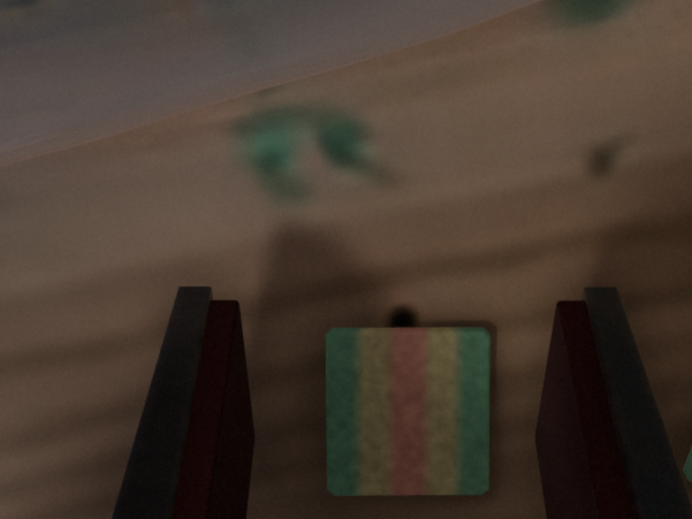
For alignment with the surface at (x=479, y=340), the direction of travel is right.
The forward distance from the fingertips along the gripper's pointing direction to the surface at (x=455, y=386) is 7 millimeters.
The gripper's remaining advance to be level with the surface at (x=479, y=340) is 10 millimeters.
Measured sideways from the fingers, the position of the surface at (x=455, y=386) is 8 millimeters to the right.
